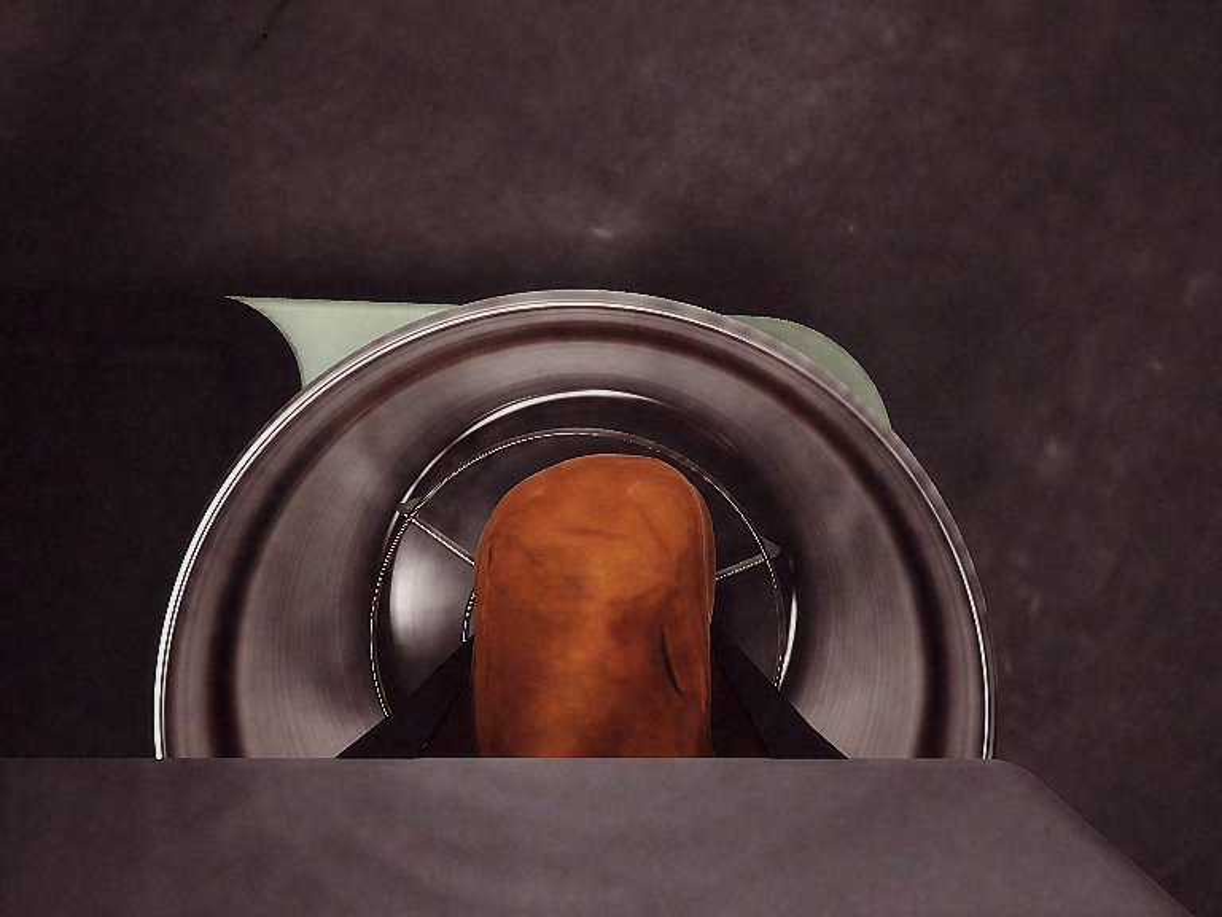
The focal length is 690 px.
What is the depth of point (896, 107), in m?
0.269
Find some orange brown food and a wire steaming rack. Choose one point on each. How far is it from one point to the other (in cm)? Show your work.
Orange brown food: pixel (573, 610), depth ≈ 11.9 cm
Wire steaming rack: pixel (416, 508), depth ≈ 18.0 cm
Difference in the image plane ≈ 4.6 cm
Depth difference = 18.0 − 11.9 = 6.1 cm
Total distance = √(difference in the image plane² + depth difference²) = √(4.6² + 6.1²) = 7.6 cm
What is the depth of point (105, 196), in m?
0.265
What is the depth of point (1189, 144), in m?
0.271
